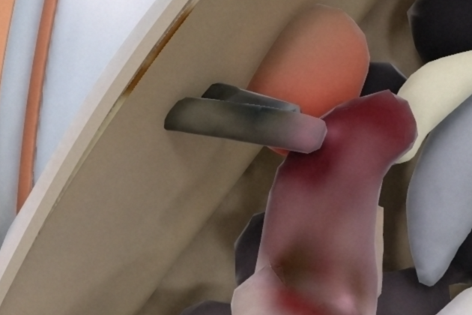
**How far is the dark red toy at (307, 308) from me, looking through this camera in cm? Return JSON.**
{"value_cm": 11}

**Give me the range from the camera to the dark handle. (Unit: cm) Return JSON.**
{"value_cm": 12}

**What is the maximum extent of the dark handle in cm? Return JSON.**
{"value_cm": 4}

